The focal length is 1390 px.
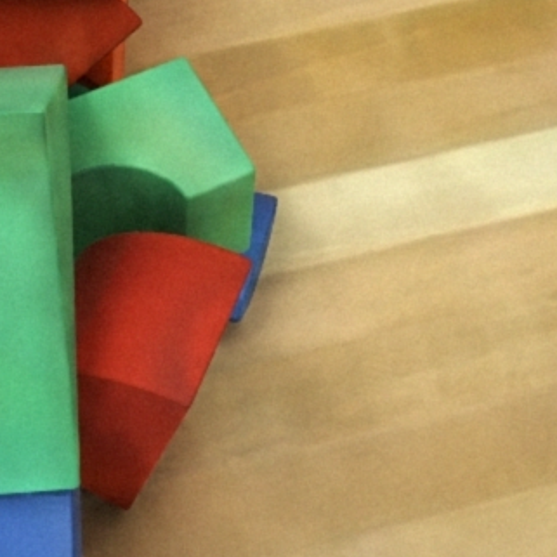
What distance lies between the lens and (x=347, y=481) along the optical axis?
35.8 cm

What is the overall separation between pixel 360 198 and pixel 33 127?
0.163 metres

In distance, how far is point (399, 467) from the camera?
0.360 meters

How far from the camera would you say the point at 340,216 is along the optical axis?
1.303 feet

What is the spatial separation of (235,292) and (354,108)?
139 millimetres

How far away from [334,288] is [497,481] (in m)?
0.069

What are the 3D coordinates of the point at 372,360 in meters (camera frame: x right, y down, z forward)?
(0.025, 0.022, 0.375)

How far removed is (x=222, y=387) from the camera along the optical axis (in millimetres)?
369

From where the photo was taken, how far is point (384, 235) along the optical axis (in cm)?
39.5

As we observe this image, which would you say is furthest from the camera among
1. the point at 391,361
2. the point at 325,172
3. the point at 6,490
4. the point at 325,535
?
the point at 325,172

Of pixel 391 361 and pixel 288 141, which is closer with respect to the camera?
pixel 391 361

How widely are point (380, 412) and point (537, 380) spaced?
0.044 m

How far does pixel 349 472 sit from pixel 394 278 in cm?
6.0

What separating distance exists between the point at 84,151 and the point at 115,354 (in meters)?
0.054

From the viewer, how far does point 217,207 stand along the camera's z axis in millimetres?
320

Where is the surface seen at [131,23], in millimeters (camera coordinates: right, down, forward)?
(-36, -62, 341)

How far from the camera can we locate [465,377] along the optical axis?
0.374 meters

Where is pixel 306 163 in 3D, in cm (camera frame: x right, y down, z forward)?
(0.8, -3.3, 40.5)

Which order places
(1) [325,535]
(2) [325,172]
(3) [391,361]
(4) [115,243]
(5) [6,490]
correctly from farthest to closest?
1. (2) [325,172]
2. (3) [391,361]
3. (1) [325,535]
4. (4) [115,243]
5. (5) [6,490]

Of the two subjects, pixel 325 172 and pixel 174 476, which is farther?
pixel 325 172

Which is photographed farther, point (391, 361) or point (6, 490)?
point (391, 361)

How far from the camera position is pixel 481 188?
405mm

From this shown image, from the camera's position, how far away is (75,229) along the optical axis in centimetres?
33.1
